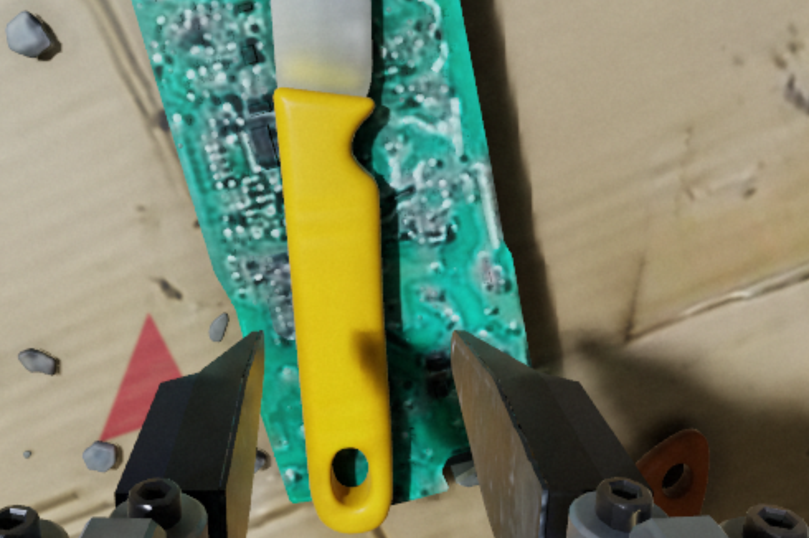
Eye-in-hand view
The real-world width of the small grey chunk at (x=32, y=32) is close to 10mm.
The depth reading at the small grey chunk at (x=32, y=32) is 201mm.
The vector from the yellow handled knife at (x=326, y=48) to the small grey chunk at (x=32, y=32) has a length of 79mm.
